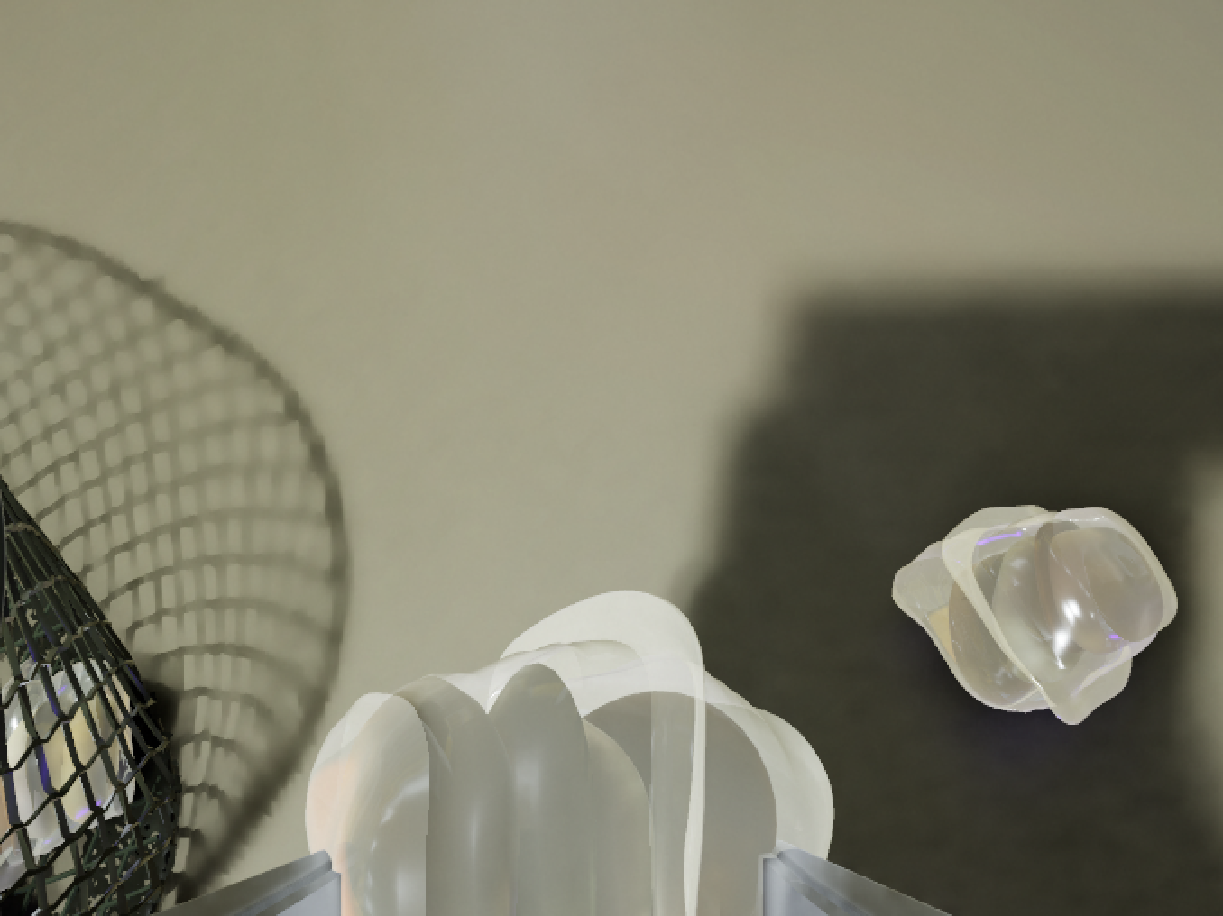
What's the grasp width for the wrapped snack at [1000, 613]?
4.0 cm

